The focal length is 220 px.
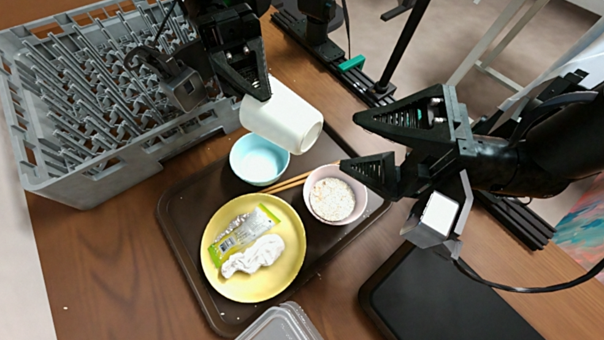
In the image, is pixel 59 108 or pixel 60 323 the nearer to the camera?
pixel 60 323

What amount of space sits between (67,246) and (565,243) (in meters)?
1.819

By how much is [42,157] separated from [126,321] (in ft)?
1.124

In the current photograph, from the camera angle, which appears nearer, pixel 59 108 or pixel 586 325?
pixel 586 325

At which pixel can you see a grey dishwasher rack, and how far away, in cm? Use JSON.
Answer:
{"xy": [35, 101], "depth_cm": 48.1}

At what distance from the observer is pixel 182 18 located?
69.7 centimetres

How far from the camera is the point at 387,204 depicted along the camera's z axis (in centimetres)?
44.5

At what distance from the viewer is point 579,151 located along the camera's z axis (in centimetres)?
16.8

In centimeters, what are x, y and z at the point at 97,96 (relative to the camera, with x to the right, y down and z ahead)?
(-50.4, -18.1, 53.0)

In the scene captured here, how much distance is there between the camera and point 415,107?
0.206 m

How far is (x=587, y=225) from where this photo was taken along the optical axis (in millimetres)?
1081

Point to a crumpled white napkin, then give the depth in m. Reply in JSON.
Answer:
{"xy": [251, 257], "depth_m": 0.374}

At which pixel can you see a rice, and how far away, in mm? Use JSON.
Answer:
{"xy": [322, 197], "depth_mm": 438}

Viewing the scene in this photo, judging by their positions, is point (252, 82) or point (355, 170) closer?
point (252, 82)

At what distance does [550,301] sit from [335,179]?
1.397ft

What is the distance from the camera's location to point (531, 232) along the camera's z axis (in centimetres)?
42.9

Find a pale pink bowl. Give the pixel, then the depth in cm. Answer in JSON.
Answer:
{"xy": [324, 173], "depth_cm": 45.0}

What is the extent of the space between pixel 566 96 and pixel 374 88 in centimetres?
41.9

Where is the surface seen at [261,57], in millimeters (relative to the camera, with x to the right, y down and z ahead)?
(-48, -132, 257)

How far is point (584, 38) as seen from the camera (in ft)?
0.960

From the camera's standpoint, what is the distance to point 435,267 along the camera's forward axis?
14.43 inches
